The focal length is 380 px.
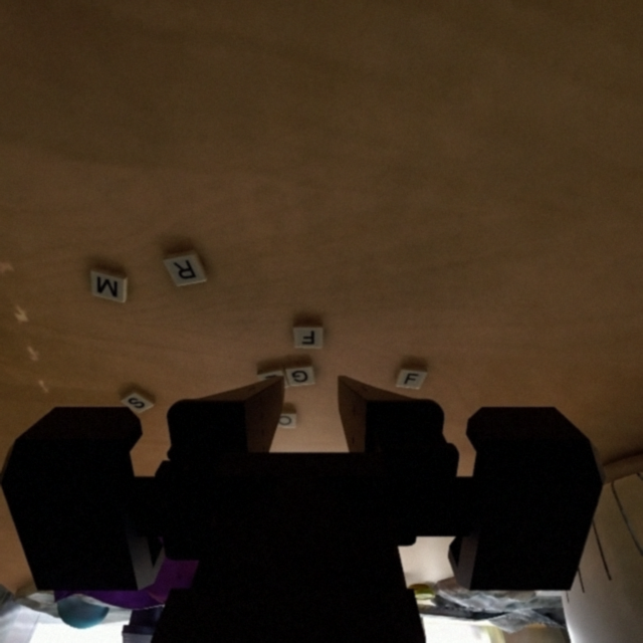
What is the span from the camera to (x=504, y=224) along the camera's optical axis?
196 mm

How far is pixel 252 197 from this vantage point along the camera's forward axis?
0.187 metres

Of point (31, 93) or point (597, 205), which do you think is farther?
point (597, 205)

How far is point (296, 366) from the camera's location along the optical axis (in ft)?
0.847

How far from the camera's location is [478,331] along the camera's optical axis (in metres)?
0.241

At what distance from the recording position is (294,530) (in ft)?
0.286

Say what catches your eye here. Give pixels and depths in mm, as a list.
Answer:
- letter tile [303, 331]: 237 mm

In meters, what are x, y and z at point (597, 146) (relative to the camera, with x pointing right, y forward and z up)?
(0.125, 0.171, 0.080)

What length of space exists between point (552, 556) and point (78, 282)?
255 mm

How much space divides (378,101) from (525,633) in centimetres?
94.0

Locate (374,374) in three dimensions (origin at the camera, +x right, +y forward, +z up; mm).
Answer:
(37, 267, -37)

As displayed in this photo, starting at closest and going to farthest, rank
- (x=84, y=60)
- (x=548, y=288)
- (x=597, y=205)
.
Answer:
(x=84, y=60)
(x=597, y=205)
(x=548, y=288)

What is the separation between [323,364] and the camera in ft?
0.857

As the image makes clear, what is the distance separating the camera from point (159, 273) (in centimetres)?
21.6

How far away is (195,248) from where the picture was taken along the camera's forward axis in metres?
0.205

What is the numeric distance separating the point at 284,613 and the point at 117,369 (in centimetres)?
23.9

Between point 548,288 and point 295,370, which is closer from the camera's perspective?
point 548,288

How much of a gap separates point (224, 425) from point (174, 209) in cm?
11.5
